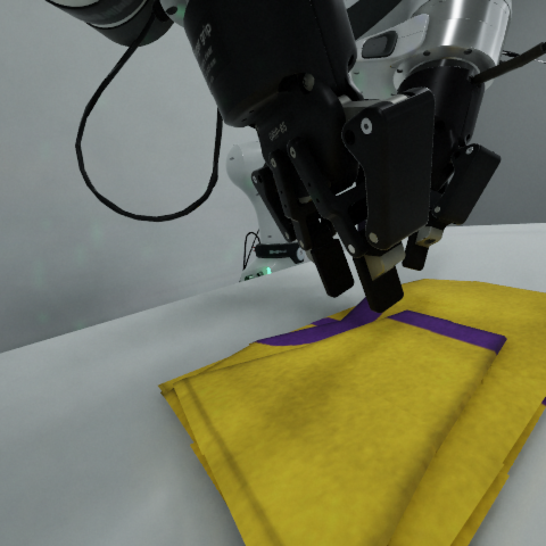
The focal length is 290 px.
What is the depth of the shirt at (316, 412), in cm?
12.1
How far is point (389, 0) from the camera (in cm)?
28.5
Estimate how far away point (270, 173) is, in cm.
20.4
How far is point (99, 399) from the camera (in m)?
0.177
